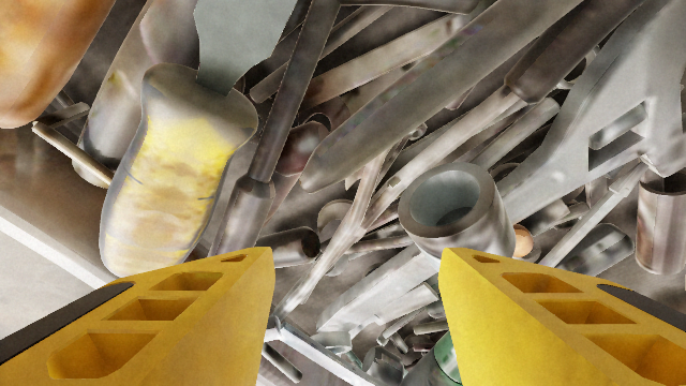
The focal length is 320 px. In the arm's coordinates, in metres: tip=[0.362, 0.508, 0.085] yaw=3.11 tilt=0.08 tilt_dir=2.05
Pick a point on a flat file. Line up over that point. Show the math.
Flat file: at (178, 135)
Going straight down, the gripper lands at: (344, 157)
Error right in the image ≈ -0.048 m
Error up in the image ≈ 0.033 m
Image right, in the arm's axes = (cos(yaw), sin(yaw)) = (cos(3.11), sin(3.11)) = (-1.000, 0.032)
Image up, in the arm's axes = (-sin(yaw), cos(yaw)) = (-0.032, -1.000)
Move = error right * image right + error up * image up = -0.048 * (-1.000, 0.032) + 0.033 * (-0.032, -1.000) = (0.047, -0.035) m
Goal = tip + move = (0.362, 0.508) + (0.047, -0.035) = (0.409, 0.473) m
Distance to move = sqrt(0.047^2 + (-0.035)^2) = 0.059 m
Lined up before the move (within 0.02 m)? 0.059 >= 0.02, so no
